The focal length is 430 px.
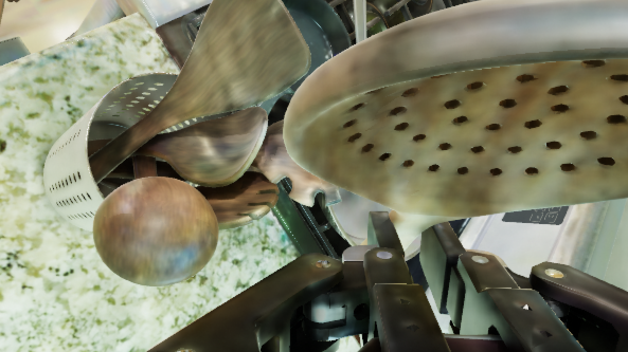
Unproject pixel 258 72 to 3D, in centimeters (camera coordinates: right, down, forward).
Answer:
(-3.5, -6.6, 27.2)

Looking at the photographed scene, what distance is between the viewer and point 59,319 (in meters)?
0.410

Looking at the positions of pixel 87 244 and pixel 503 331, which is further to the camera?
pixel 87 244

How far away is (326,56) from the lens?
63.3 cm

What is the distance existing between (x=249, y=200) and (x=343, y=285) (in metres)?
0.198

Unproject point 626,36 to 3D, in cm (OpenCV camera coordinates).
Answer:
(2.8, -1.2, 3.7)

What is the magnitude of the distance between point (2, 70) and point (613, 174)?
484 mm

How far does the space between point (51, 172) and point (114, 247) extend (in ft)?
0.588

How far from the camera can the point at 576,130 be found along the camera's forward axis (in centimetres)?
8.3

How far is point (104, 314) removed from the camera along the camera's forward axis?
1.425 feet

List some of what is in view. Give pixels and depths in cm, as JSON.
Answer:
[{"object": "wooden spoon", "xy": [172, 211], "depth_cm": 25.2}, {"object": "wooden spatula", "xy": [218, 78], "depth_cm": 29.5}]

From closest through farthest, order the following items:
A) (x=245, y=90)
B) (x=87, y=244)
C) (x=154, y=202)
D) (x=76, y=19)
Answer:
(x=154, y=202) < (x=245, y=90) < (x=87, y=244) < (x=76, y=19)

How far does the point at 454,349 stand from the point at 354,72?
0.068m

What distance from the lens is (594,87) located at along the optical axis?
0.226 ft

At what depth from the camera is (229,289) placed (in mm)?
525

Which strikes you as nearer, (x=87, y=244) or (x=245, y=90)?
(x=245, y=90)

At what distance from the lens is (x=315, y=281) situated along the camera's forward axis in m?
0.109

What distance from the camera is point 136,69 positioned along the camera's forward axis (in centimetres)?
48.0
